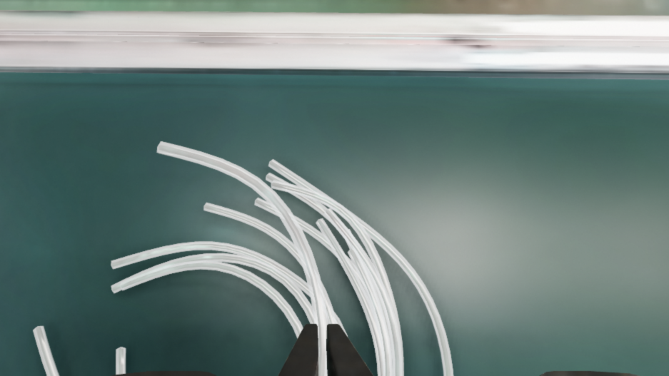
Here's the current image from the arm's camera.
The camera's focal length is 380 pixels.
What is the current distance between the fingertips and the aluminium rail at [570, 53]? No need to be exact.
22 cm.
